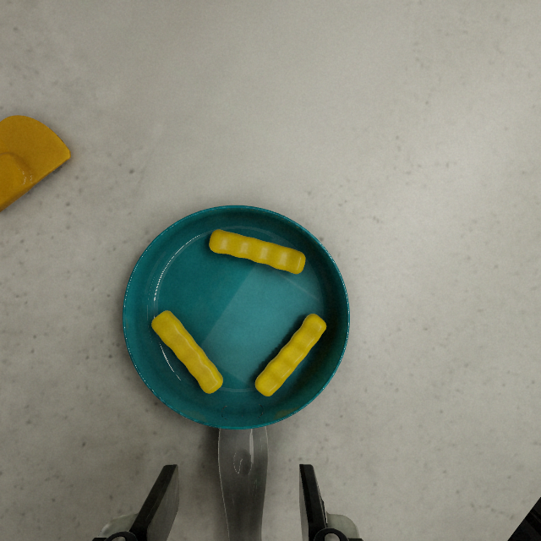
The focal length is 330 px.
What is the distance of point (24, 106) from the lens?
0.180 meters

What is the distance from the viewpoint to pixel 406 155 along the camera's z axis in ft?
0.604

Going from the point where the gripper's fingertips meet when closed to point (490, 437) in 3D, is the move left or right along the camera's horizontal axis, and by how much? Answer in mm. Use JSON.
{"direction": "right", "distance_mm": 146}

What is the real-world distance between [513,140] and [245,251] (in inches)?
6.42

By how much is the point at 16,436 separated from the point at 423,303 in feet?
0.827

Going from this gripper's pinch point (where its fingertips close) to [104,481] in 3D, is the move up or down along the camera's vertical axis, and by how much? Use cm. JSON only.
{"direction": "down", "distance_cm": 2.7}

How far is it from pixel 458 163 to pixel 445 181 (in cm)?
1.2

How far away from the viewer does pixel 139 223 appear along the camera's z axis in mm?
185

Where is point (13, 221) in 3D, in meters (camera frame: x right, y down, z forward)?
(-0.145, -0.027, 0.184)

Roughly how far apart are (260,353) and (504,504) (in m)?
0.176

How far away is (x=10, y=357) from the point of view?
0.623ft

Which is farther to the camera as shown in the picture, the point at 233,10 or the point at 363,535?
the point at 363,535

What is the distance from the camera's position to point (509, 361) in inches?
7.61

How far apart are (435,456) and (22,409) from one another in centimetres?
24.7

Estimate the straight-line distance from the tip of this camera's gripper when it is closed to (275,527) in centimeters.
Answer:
7.4

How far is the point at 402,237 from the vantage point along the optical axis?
0.187 m

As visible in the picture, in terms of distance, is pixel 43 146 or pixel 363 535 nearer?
pixel 43 146

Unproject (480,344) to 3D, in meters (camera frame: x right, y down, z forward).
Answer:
(0.124, 0.043, 0.192)

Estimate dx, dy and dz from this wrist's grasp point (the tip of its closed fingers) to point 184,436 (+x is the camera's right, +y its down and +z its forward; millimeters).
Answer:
(-37, 0, 38)

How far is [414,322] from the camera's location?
191mm

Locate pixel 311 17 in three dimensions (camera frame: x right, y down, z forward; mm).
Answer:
(22, -138, 178)

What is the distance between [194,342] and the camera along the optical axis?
0.182 m

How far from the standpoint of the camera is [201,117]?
182mm

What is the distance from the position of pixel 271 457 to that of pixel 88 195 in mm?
186
